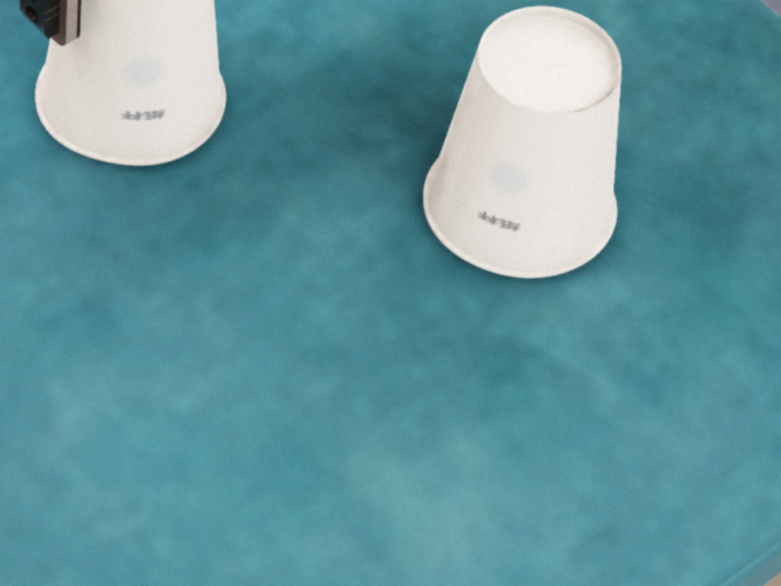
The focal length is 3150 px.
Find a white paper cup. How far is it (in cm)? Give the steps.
Position in the image: (532, 62)
Endpoints: (517, 276), (526, 7)
Size in the image = √((526 − 517)² + (276 − 7)²) = 269 px
Physical size ≈ 10.2 cm
Distance = focal length × physical size / size in the image = 3150 × 10.2 / 269 = 119.4 cm
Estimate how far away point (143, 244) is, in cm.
117.2
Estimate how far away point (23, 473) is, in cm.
110.2
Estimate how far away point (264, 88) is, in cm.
122.7
